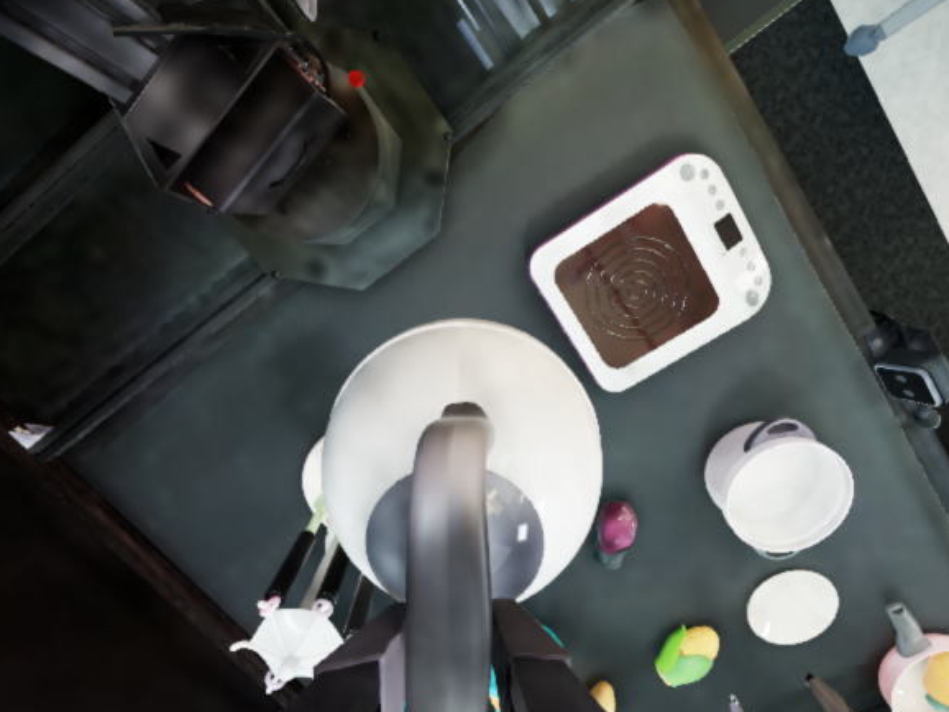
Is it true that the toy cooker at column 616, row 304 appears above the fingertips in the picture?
Yes.
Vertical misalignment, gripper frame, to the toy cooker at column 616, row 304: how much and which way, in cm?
8.2 centimetres up relative to the gripper axis.
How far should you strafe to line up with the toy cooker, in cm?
My estimate is 12.6 centimetres right.
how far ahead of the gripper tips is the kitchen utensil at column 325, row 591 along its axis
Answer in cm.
Estimated 17.3 centimetres.
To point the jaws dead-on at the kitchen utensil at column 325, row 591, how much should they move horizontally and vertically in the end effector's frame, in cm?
It's 9.3 centimetres left and 10.3 centimetres down.
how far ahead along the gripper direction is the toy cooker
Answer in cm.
Around 29.1 centimetres to go.
